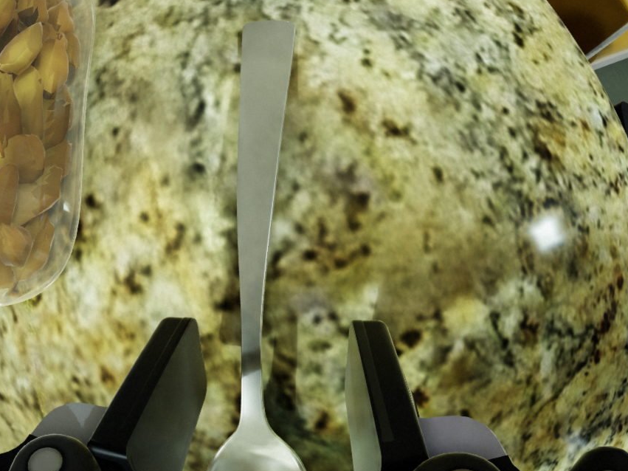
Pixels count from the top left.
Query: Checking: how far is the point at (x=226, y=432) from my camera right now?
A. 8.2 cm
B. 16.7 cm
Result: A
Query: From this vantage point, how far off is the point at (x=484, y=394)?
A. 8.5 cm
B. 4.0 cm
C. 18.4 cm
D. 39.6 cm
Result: A
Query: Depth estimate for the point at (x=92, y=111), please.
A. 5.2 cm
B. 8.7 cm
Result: B
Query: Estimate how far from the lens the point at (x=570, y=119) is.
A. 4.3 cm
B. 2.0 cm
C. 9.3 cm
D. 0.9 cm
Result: C
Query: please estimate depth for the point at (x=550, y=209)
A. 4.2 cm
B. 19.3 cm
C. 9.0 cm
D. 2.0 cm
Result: C
